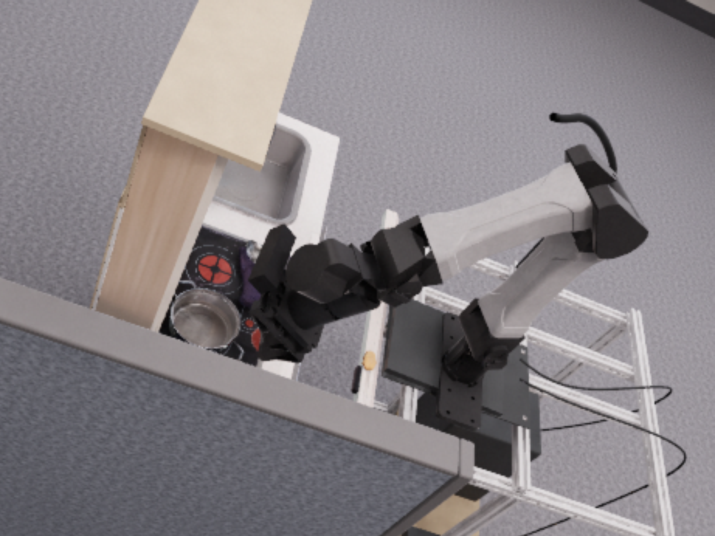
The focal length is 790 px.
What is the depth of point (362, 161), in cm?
248.7
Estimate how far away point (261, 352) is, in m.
1.049
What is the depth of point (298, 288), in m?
0.882
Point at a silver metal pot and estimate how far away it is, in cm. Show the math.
Pixel: (210, 330)
Opposite edges: (172, 306), (240, 330)
Size in pixels = √((240 − 172)² + (330 − 306)²) = 72 px
Real size ≈ 10.1 cm
Distance from the camera = focal length × real size / size in pixels = 790 × 10.1 / 72 = 110.8 cm
